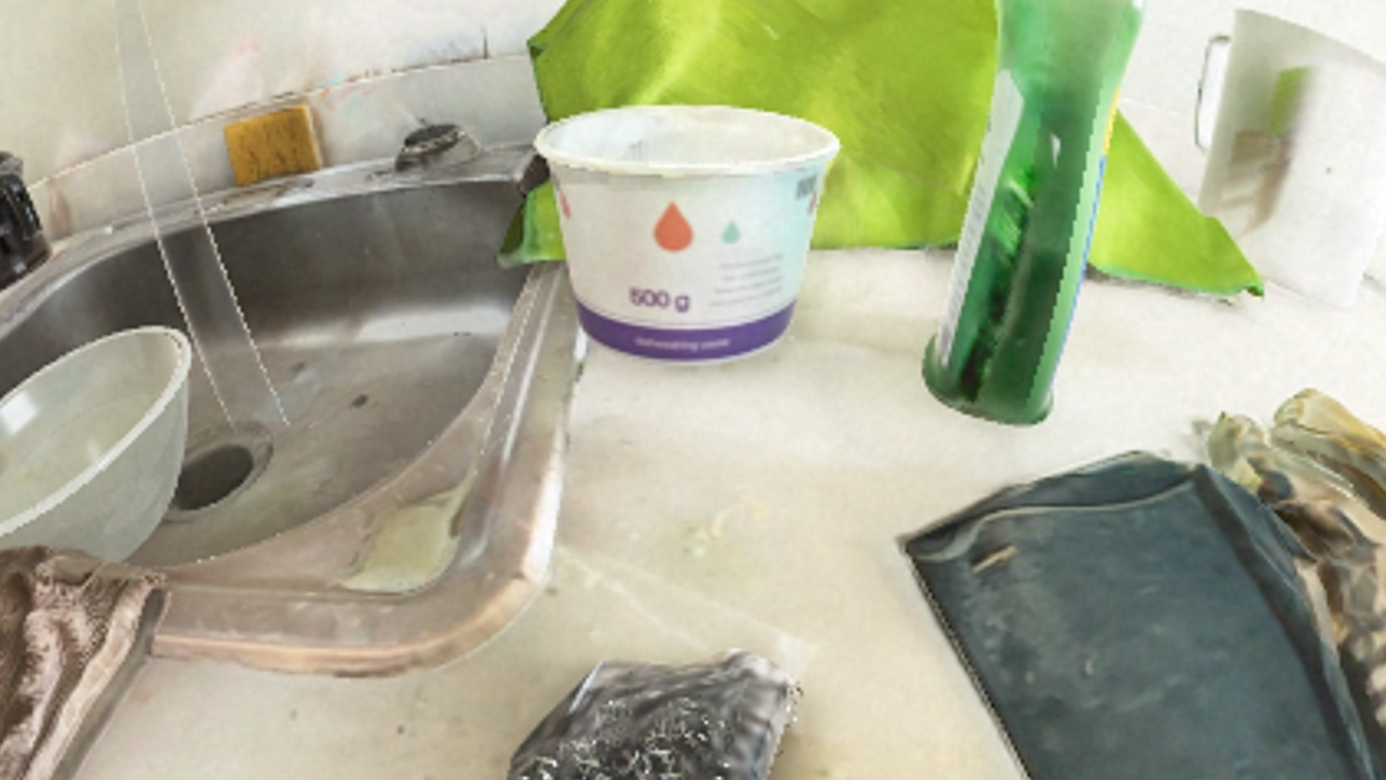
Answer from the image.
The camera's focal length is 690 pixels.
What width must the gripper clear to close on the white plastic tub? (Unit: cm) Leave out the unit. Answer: 9.4
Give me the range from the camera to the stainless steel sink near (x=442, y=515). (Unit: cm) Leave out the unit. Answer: 20.9
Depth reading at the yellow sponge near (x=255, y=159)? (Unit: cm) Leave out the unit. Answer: 55.3
